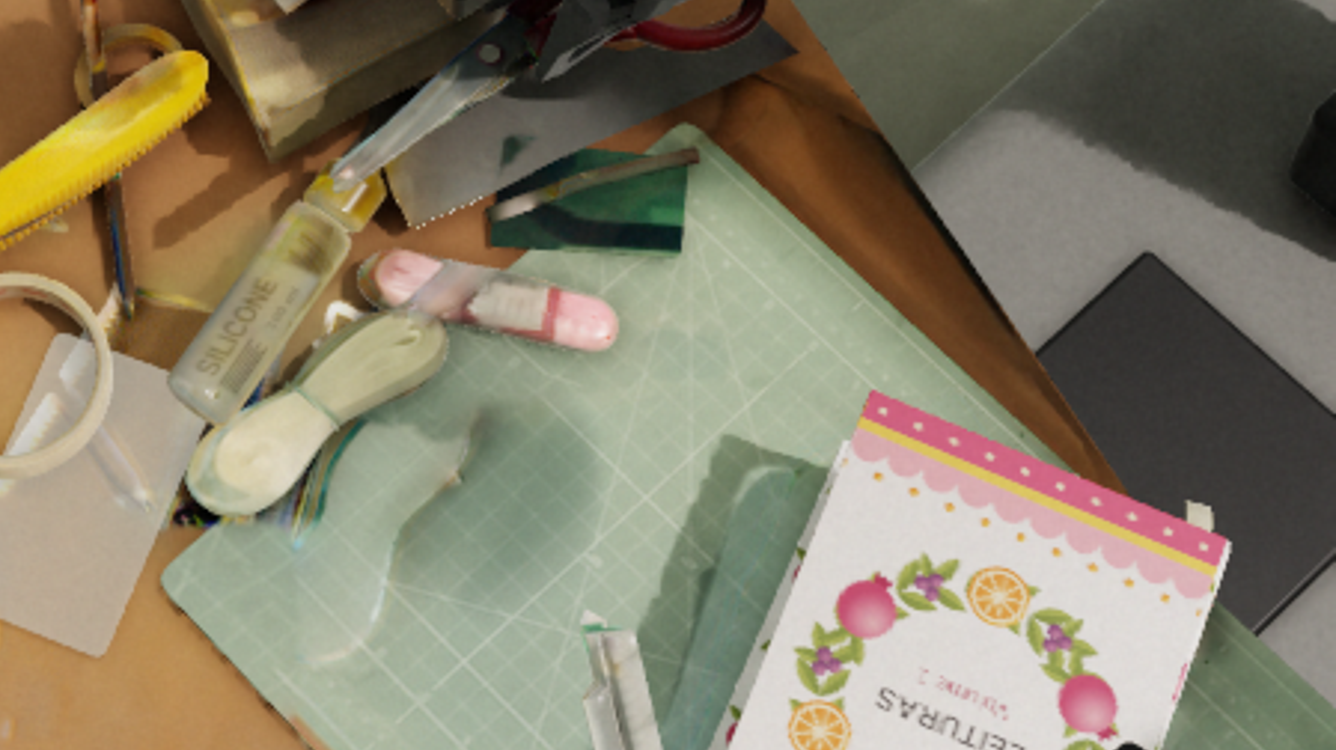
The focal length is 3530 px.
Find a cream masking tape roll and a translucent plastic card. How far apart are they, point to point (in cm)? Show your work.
Cream masking tape roll: pixel (102, 394), depth ≈ 144.7 cm
Translucent plastic card: pixel (75, 525), depth ≈ 144.0 cm
Difference across the image ≈ 5.4 cm
Depth difference = 144.7 − 144.0 = 0.7 cm
Straight-line distance = √(difference across the image² + depth difference²) = √(5.4² + 0.7²) = 5.4 cm
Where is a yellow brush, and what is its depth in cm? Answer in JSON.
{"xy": [46, 165], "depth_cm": 146.7}
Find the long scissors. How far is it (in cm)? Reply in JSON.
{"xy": [510, 37], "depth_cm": 142.9}
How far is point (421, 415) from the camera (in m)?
1.453
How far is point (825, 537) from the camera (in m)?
1.349
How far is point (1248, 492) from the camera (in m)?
1.969
